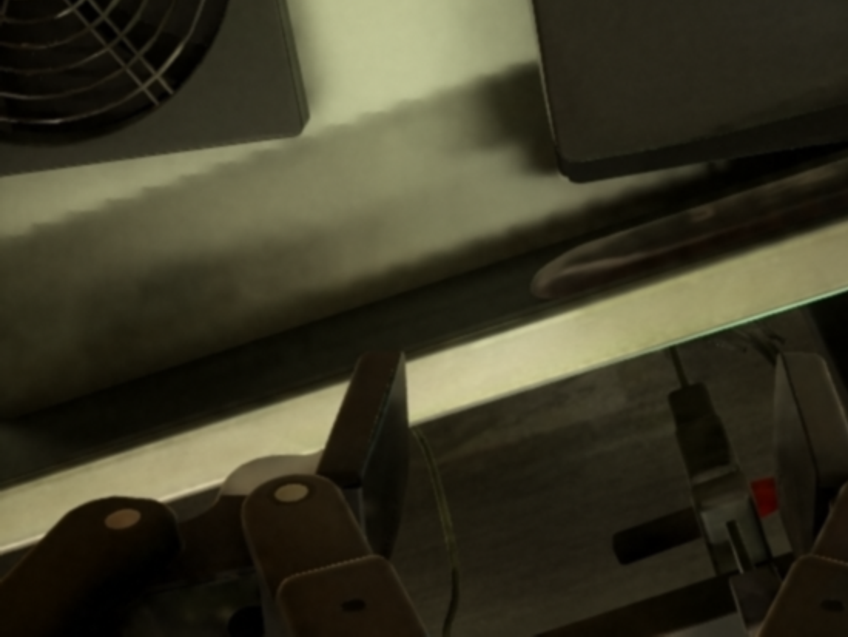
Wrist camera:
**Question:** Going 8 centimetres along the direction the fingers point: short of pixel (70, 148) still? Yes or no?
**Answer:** yes

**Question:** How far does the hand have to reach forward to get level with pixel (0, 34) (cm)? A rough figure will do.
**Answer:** 15

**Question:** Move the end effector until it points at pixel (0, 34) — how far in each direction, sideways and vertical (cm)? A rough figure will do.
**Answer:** 16 left, 3 up

